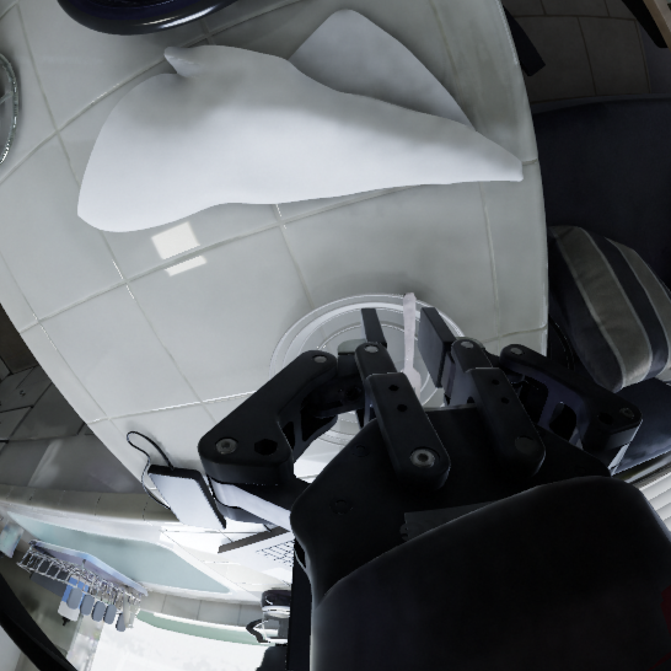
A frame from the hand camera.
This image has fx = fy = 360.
Query: What's the distance from my viewpoint to the metal paper towel holder at 12,94? A rough figure will do.
Result: 7 inches
Query: Estimate how far from the lens the white crumpled paper towel at 270,112 is. A rough figure will do.
Result: 7 inches
Query: Estimate how far from the lens the dish rack at 71,557 is. A rough figure will do.
Result: 33 inches
Query: From this vantage point, how far off is the spot at pixel 275,32? A rough figure will do.
Result: 7 inches
Query: What's the as-the-crow-flies distance from the striped pillow at 606,321 to the metal paper towel holder at 12,94? A rough figure will do.
Result: 35 inches
Query: depth of the striped pillow at 606,321
A rough figure will do.
Result: 21 inches
Query: What distance separates the spot at pixel 149,556 from the camera? A rough figure will do.
Result: 38 inches
